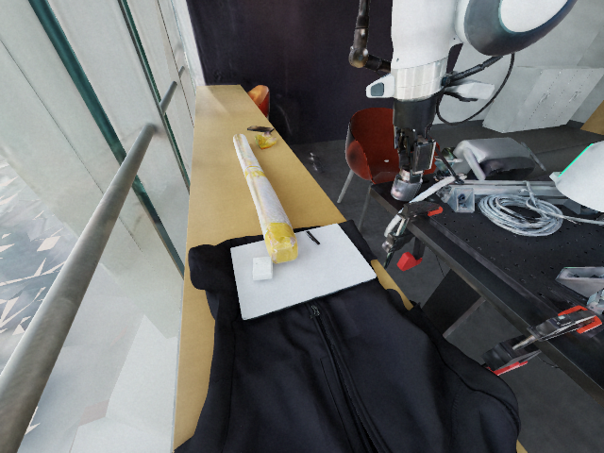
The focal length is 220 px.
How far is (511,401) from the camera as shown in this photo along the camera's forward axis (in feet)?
0.922

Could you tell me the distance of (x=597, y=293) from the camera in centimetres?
32.0

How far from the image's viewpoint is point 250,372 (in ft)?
1.117

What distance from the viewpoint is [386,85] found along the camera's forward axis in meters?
0.402

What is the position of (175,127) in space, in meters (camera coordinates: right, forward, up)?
(-0.969, 1.676, 0.753)

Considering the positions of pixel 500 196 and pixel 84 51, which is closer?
pixel 500 196

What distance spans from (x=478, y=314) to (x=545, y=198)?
3.330ft

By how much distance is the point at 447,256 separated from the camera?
41.1 cm

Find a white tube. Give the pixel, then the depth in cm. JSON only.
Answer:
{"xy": [271, 207], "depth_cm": 57.9}

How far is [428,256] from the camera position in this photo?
1568mm

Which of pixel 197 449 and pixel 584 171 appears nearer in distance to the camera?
pixel 197 449

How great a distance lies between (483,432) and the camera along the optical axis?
0.277m

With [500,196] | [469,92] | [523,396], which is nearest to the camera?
[469,92]

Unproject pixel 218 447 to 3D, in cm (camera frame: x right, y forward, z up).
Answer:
(-10.6, 27.8, -28.0)

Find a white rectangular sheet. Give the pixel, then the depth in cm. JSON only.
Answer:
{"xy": [316, 268], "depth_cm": 50.6}

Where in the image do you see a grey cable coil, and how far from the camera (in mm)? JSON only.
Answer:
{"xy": [546, 215], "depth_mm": 456}

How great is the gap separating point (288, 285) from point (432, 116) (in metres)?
0.434

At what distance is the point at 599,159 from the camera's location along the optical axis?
15.90 inches

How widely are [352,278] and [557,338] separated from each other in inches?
11.91

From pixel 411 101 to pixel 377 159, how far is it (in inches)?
59.92
